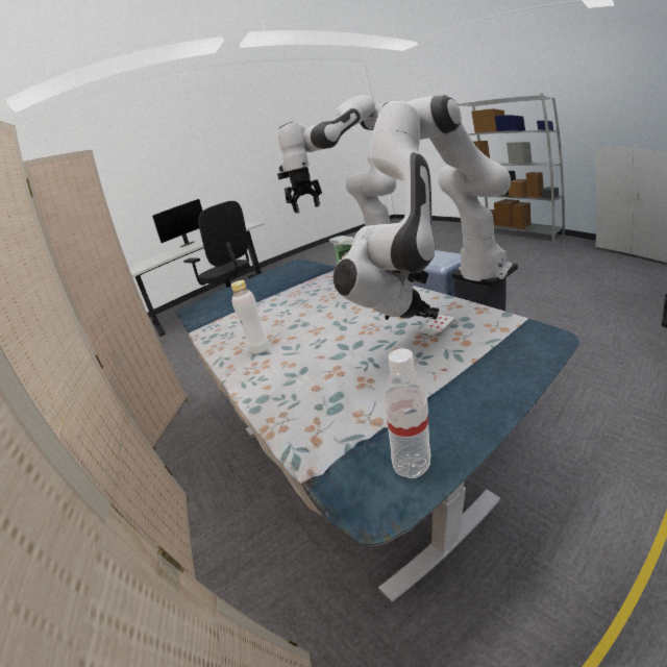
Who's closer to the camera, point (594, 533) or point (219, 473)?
Point (594, 533).

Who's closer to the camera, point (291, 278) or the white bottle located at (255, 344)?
The white bottle located at (255, 344).

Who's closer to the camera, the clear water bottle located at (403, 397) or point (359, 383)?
The clear water bottle located at (403, 397).

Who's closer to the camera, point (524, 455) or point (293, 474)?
Point (293, 474).

